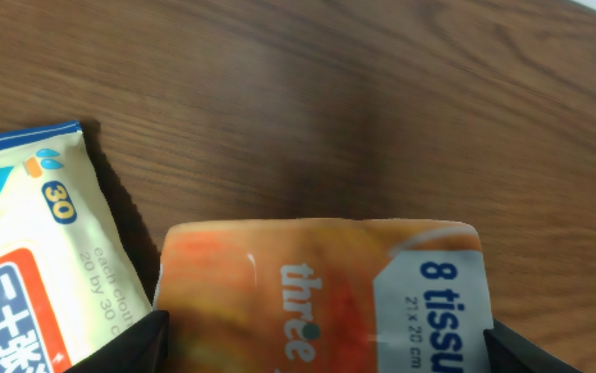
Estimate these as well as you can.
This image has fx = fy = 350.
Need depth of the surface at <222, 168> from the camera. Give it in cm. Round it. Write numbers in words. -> twenty-two centimetres
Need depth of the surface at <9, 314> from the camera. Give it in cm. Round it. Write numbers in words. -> fourteen centimetres
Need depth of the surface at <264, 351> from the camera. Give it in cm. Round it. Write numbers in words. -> eight centimetres
